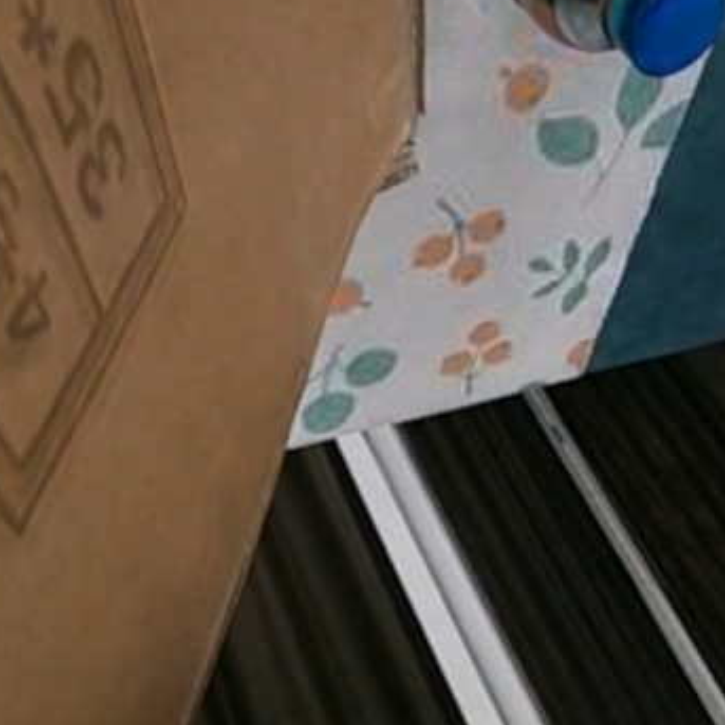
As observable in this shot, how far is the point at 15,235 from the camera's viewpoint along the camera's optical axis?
0.078 m

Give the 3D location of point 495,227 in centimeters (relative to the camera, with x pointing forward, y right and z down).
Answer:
(49.0, 7.0, -6.6)

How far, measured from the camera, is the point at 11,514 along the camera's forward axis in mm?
80

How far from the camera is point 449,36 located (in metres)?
0.403

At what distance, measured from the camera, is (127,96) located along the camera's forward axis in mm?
95

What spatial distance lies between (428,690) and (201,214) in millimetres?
741

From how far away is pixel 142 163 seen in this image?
0.325ft

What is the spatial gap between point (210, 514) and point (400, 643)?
73.5cm

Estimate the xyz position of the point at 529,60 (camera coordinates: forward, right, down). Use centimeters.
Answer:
(42.5, 7.5, -12.8)

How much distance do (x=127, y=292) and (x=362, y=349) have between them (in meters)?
0.423

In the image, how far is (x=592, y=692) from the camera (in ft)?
2.801

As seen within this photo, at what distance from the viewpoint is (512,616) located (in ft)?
2.786

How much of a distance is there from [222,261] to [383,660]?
0.745 metres

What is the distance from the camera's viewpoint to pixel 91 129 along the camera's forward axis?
3.49 inches

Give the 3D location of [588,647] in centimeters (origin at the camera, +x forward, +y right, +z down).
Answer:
(91.9, 23.4, 29.5)

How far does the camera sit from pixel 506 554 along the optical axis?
3.077ft
